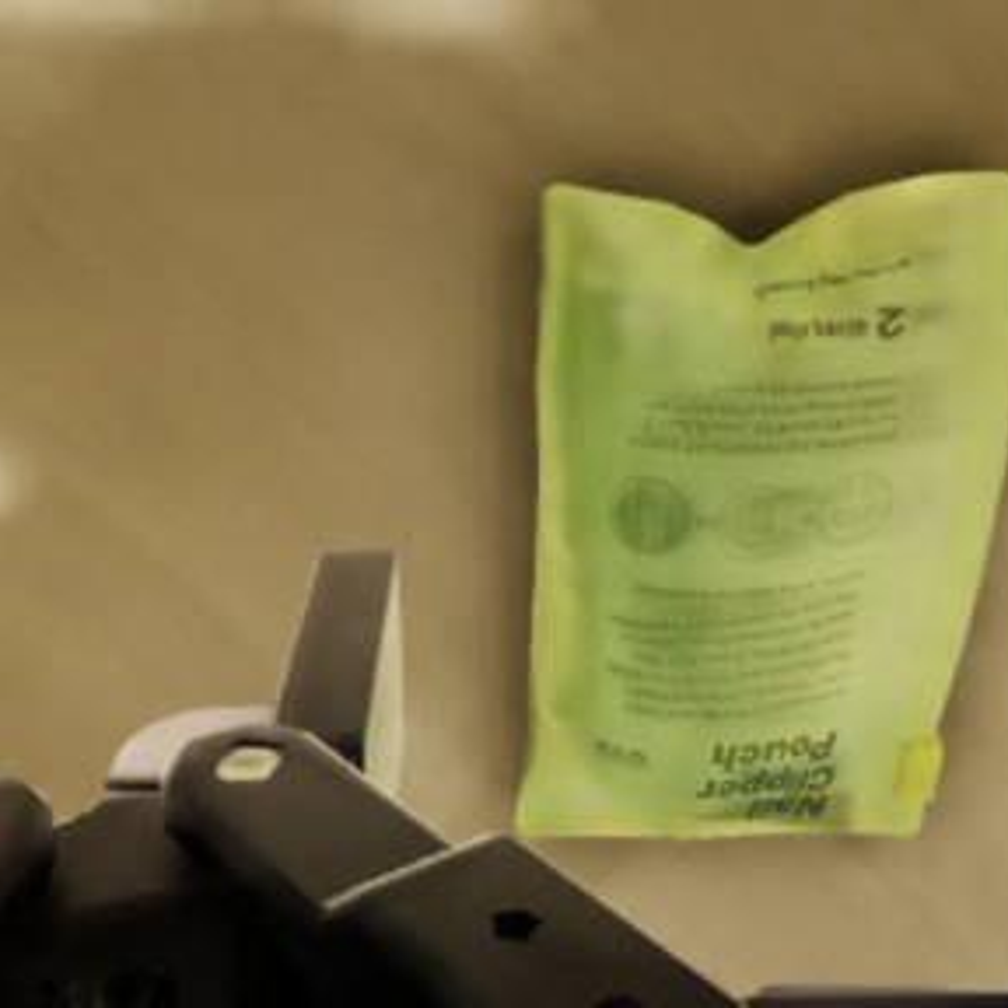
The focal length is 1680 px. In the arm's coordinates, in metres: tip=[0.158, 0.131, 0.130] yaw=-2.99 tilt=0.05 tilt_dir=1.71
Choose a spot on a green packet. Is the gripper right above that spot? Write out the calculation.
Green packet: pixel (687, 561)
Going straight down, the gripper lands at: (765, 453)
Offset right in the picture ~ -0.009 m
Offset up in the picture ~ -0.014 m
Picture right, in the arm's axes = (cos(yaw), sin(yaw)) = (cos(-2.99), sin(-2.99)) = (-0.989, -0.151)
Picture up, in the arm's axes = (-sin(yaw), cos(yaw)) = (0.151, -0.989)
Move = offset right * picture right + offset up * picture up = -0.009 * (-0.989, -0.151) + (-0.014) * (0.151, -0.989) = (0.007, 0.015) m
Goal = tip + move = (0.158, 0.131) + (0.007, 0.015) = (0.165, 0.146) m
Distance to move = sqrt(0.007**2 + 0.015**2) = 0.017 m
Lined up (within 0.02 m)? 0.017 < 0.02, so yes
